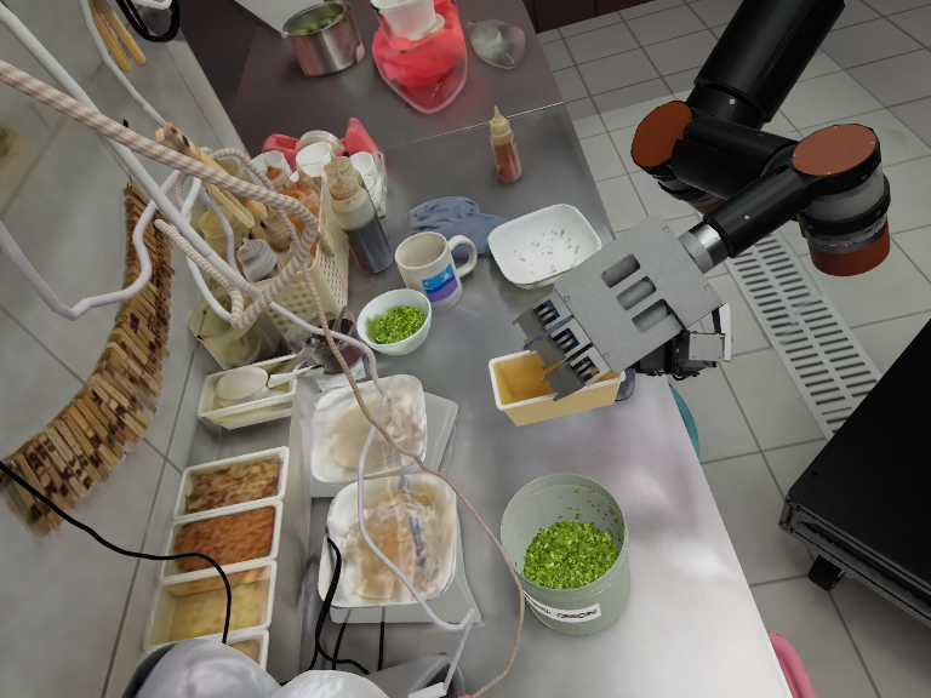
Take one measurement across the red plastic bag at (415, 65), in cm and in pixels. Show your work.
Physical size ≈ 20.2 cm
Edge pixels: (384, 81), (464, 41)
Size in pixels = sqrt((464 - 384)^2 + (81 - 41)^2) = 89 px
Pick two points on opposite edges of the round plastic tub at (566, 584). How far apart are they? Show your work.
Physical size ≈ 15.7 cm
Edge pixels: (538, 477), (607, 625)
Size in pixels = sqrt((607 - 538)^2 + (625 - 477)^2) = 163 px
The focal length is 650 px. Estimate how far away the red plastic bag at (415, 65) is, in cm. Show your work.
Depth = focal length * physical size / size in pixels = 650 * 20.2 / 89 = 147.5 cm
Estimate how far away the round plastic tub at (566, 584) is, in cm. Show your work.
Depth = focal length * physical size / size in pixels = 650 * 15.7 / 163 = 62.6 cm
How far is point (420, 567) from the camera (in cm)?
67.5
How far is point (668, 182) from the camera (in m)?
0.806
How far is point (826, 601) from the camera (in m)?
1.327
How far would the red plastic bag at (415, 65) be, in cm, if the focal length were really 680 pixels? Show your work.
Depth = focal length * physical size / size in pixels = 680 * 20.2 / 89 = 154.3 cm
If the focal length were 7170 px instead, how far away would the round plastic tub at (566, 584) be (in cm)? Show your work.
Depth = focal length * physical size / size in pixels = 7170 * 15.7 / 163 = 690.6 cm
